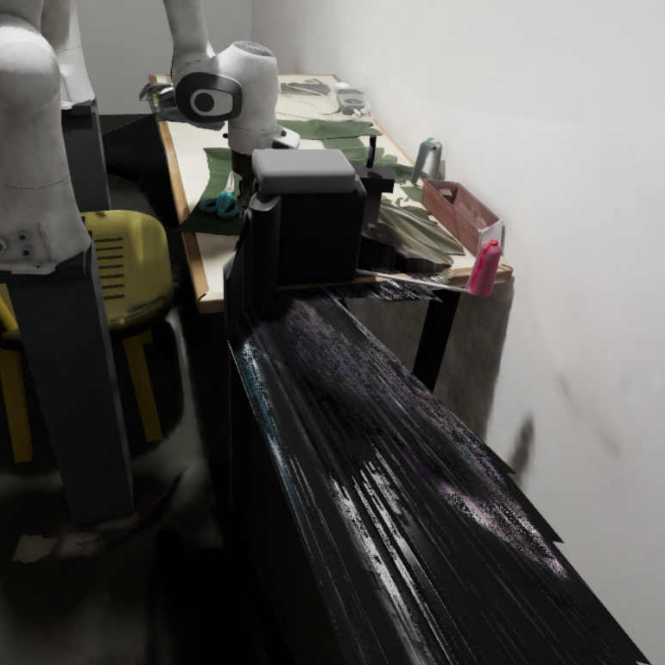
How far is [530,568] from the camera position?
710mm

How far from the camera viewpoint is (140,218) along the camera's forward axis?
1746 millimetres

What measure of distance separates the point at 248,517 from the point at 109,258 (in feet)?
2.548

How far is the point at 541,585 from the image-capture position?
69.5 cm

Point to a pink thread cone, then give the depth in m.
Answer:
[484, 262], 1.022 m

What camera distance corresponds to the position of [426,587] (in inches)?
26.76

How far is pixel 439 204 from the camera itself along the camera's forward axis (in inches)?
50.84

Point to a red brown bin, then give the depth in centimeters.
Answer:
[446, 201], 125.6 centimeters

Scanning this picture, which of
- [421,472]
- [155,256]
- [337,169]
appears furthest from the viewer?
[155,256]

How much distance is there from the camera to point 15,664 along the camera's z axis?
1264mm

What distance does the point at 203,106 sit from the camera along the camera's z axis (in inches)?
38.53

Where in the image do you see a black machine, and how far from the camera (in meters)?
(308,211), 0.982 meters

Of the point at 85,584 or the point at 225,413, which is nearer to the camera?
the point at 85,584

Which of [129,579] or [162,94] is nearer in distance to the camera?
[129,579]

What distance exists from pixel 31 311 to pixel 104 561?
2.238ft

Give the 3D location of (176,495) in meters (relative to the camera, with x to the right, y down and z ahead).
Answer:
(-0.408, 0.423, 1.597)

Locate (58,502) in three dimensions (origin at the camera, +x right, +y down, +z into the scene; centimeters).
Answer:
(-69.7, 42.9, 154.8)

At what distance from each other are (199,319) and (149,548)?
2.857 feet

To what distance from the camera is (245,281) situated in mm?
993

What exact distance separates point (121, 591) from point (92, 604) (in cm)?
6.3
